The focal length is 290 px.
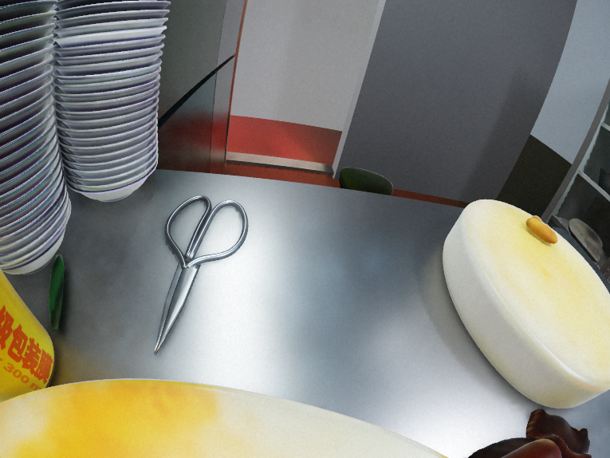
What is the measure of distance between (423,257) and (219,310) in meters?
0.273

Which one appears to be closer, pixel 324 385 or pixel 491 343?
pixel 324 385

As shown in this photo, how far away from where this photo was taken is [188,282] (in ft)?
0.829

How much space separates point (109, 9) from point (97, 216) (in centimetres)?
24.0

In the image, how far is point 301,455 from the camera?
105 millimetres

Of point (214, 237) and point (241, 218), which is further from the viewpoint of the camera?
point (241, 218)

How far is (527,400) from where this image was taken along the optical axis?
21.0 centimetres

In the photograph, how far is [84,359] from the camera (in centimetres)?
16.9

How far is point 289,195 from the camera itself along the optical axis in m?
0.415

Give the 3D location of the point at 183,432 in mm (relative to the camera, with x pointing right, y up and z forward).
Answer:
(-56, -94, 101)

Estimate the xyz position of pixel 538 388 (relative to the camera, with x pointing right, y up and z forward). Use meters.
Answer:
(0.246, -0.168, 0.197)

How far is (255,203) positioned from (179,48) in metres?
0.338

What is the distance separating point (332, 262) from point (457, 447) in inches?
9.29

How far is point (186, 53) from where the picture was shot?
1.519 ft

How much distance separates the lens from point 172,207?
0.340m

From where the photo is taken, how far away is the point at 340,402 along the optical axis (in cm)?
20.0

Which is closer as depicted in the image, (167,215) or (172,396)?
(172,396)
